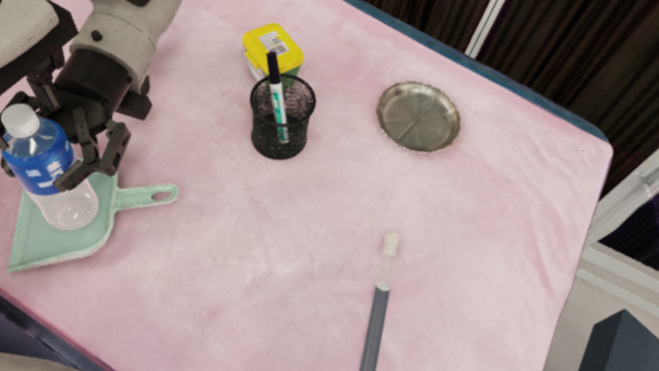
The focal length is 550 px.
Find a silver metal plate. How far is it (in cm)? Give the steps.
Pixel: (416, 118)
Edges: (376, 117), (461, 117)
Span in the image = 461 - 376 = 85 px
True span: about 13.9 cm
Depth = focal length * true span / span in the image = 550 * 13.9 / 85 = 89.9 cm
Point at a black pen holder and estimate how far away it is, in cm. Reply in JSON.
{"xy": [264, 144], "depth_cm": 78.8}
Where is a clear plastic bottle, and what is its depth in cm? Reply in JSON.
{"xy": [35, 155], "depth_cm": 56.9}
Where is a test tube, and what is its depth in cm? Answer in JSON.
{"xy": [366, 368], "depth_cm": 64.8}
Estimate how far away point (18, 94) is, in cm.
64.0
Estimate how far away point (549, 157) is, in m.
0.890
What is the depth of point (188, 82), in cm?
86.5
